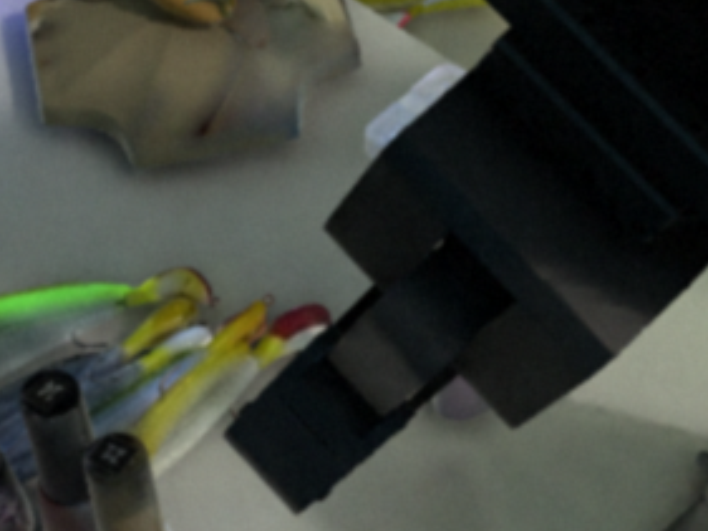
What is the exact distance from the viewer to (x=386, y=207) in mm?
307

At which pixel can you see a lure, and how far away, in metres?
(41, 305), 0.614 metres

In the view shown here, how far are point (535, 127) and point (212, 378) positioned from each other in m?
0.310

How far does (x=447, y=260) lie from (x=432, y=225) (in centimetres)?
1.7

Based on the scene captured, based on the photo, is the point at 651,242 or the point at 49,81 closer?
the point at 651,242

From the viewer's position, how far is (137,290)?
0.617m

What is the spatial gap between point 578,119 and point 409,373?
62 millimetres

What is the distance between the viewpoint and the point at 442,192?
0.296 m

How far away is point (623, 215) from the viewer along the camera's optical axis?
29.2 cm

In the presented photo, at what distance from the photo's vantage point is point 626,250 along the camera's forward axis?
0.299 m

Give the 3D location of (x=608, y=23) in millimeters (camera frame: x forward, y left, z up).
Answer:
(291, -42, 40)

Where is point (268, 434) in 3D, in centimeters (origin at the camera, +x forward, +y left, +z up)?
(38.3, 1.9, -3.8)

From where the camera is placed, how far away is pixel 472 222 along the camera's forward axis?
11.64 inches

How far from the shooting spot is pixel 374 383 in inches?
13.61

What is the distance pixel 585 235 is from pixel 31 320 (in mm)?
356

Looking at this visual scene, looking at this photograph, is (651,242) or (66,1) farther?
(66,1)

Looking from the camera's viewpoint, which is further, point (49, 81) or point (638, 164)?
point (49, 81)

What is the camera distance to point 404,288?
314mm
